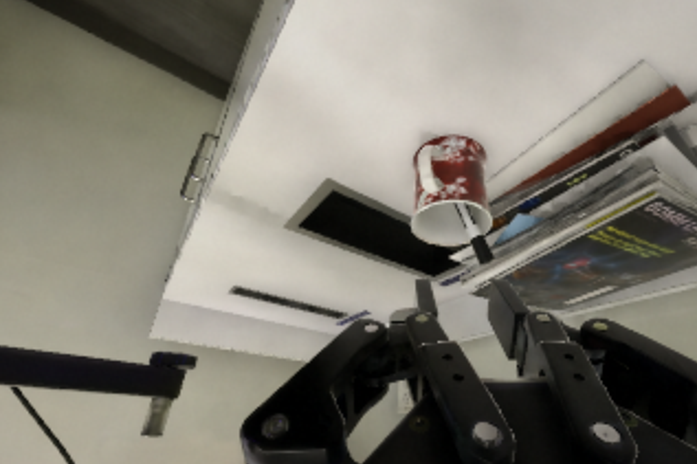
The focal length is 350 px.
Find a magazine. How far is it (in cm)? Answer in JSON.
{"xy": [537, 199], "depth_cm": 43.6}
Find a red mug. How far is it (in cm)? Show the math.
Position in the image: (456, 163)
Opposite edges: (451, 134), (451, 246)
Size in the image = 246 - 134 = 112 px
Physical size ≈ 13.1 cm
Depth = focal length * physical size / size in the image = 350 * 13.1 / 112 = 40.9 cm
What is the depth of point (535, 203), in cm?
44.4
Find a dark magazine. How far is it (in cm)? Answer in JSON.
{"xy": [654, 232], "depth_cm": 37.0}
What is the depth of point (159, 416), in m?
0.29
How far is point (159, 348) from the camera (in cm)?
93.3
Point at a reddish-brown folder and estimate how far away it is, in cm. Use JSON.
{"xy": [601, 141], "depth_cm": 38.6}
